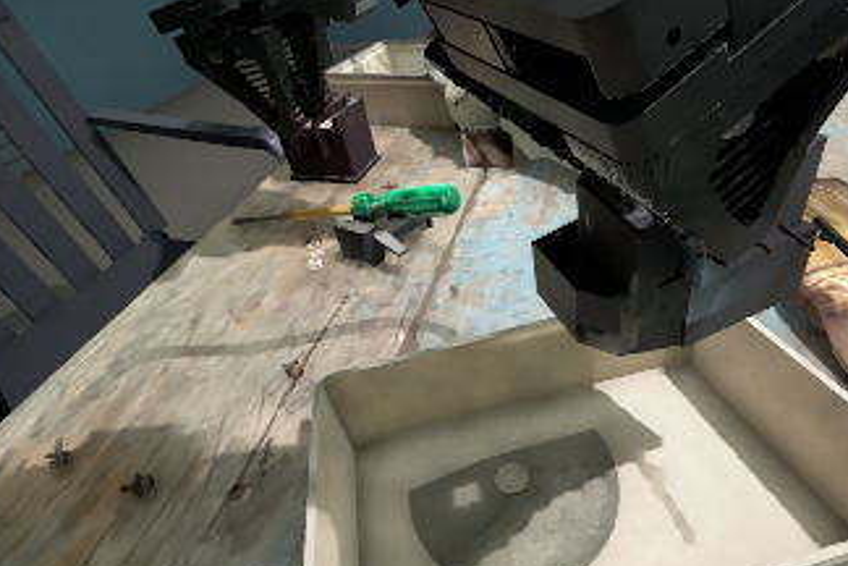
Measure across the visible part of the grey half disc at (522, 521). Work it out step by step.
Real size ≈ 9.0 cm
Edges: (425, 550), (619, 494)
Size in the image = sqrt((619 - 425)^2 + (550 - 494)^2) = 202 px
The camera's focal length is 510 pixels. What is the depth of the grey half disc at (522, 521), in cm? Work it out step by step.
Distance = focal length * real size / size in the image = 510 * 9.0 / 202 = 22.7 cm
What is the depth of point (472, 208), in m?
0.445
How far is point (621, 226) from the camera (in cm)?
14.5
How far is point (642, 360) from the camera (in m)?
0.277
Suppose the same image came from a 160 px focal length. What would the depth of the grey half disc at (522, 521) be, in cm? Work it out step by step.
Distance = focal length * real size / size in the image = 160 * 9.0 / 202 = 7.1 cm
